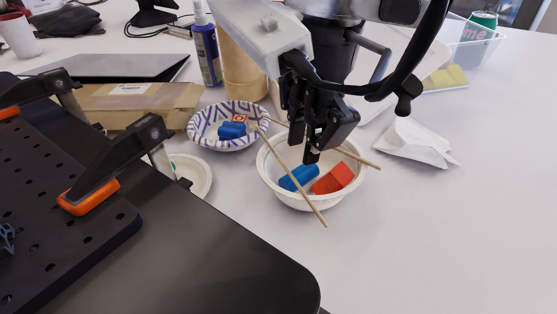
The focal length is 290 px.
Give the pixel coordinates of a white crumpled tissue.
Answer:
[414,135]

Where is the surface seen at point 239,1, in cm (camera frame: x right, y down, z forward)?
(-3.4, -13.5, 25.4)

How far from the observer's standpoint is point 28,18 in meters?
1.184

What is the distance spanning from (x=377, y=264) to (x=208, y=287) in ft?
0.765

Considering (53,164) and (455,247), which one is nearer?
(53,164)

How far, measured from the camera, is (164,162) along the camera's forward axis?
11.57 inches

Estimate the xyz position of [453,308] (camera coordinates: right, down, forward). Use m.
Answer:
(0.186, 0.161, 0.310)

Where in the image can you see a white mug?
(24, 37)

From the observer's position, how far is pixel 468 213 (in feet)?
1.319

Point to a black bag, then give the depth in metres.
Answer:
(76, 23), 1.064 metres

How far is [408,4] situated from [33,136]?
0.380 meters

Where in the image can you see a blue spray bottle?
(206, 54)

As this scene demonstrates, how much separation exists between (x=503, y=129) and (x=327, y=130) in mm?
440

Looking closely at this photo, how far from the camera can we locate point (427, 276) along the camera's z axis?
33.8 cm

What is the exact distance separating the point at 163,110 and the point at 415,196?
45.8cm

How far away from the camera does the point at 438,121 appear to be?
0.570 metres

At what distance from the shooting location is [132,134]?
0.819 feet

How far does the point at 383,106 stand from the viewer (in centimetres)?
53.4

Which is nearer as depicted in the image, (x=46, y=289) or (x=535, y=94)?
(x=46, y=289)

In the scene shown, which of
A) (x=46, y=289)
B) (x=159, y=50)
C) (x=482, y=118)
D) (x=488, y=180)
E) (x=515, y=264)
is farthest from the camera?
(x=159, y=50)

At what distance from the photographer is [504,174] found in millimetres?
455
